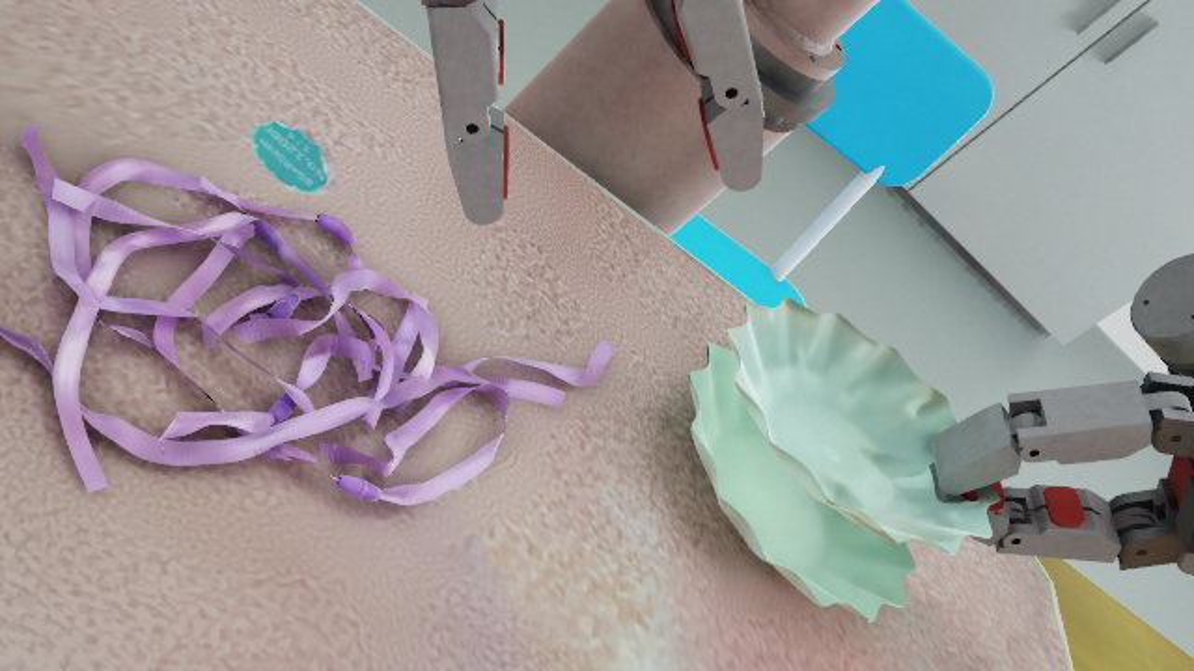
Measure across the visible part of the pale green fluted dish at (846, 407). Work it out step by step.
Real size ≈ 18.1 cm
Edge pixels: (746, 322), (976, 536)
Size in pixels = √((976 - 746)² + (536 - 322)²) = 314 px
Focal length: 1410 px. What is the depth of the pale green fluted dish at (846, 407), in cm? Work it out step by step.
Depth = focal length × real size / size in pixels = 1410 × 18.1 / 314 = 81.3 cm
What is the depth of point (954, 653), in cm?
91.8
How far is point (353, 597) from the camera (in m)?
0.60
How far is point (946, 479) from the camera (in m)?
0.83
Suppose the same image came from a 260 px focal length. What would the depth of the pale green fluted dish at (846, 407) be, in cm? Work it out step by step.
Depth = focal length × real size / size in pixels = 260 × 18.1 / 314 = 15.0 cm
